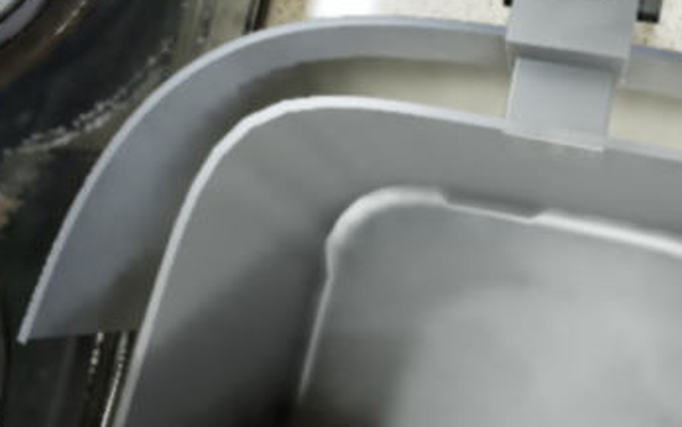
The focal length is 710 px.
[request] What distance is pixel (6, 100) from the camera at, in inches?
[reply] 13.5
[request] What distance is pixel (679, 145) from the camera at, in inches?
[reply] 10.7
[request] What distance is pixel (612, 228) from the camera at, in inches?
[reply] 11.2
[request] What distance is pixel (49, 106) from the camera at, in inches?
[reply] 13.2
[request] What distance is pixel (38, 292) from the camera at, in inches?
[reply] 8.3
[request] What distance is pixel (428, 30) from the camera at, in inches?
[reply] 7.8
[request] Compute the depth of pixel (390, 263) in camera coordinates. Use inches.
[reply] 12.3
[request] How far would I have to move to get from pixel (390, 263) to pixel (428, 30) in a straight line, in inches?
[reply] 5.4
